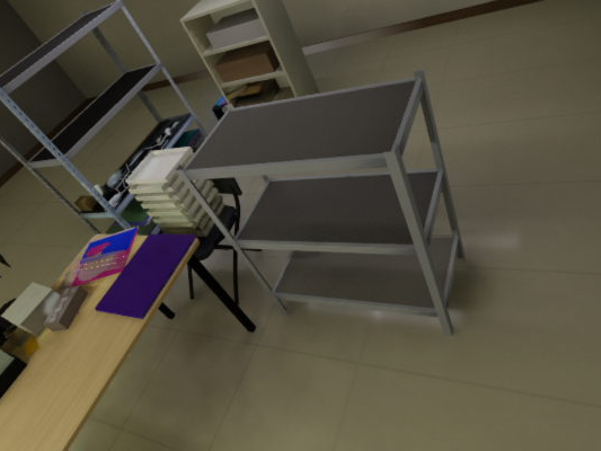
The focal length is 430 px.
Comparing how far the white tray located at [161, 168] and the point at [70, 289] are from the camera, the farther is the white tray located at [161, 168].
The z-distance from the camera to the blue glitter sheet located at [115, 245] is 7 ft.
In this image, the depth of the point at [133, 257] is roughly 7 ft.
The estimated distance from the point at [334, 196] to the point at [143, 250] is 3 ft.
